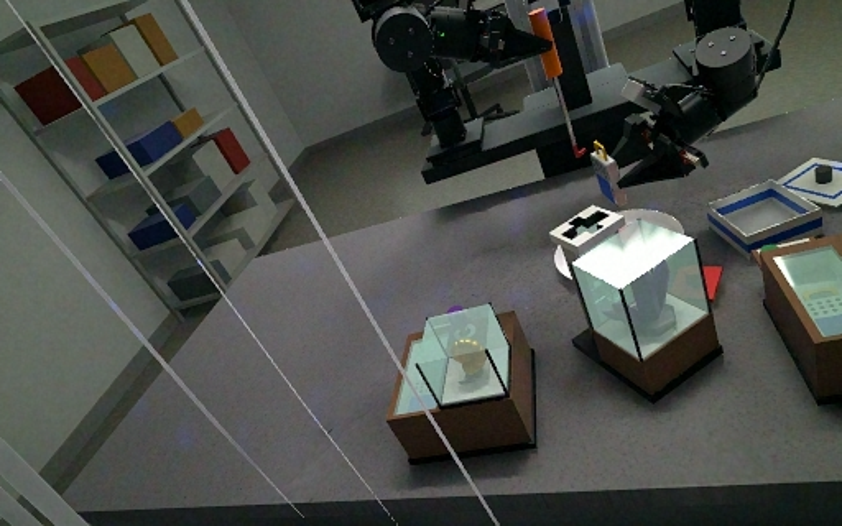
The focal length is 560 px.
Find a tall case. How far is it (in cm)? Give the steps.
Location: (643, 319)
Opposite edges: (616, 213), (660, 399)
Span in the image = sqrt((660 - 616)**2 + (399 - 213)**2) = 191 px
Actual span ~ 20.8 cm
Depth = focal length * actual span / span in the image = 560 * 20.8 / 191 = 61.0 cm
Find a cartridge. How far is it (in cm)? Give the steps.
Location: (610, 178)
Opposite edges: (598, 143), (617, 206)
Span in the image = sqrt((617 - 598)**2 + (206 - 143)**2) = 66 px
Actual span ~ 9.4 cm
Depth = focal length * actual span / span in the image = 560 * 9.4 / 66 = 79.8 cm
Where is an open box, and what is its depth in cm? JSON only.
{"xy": [740, 226], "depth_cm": 78.5}
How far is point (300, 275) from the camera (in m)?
1.276
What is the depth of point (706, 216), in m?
0.843
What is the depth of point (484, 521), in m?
0.671
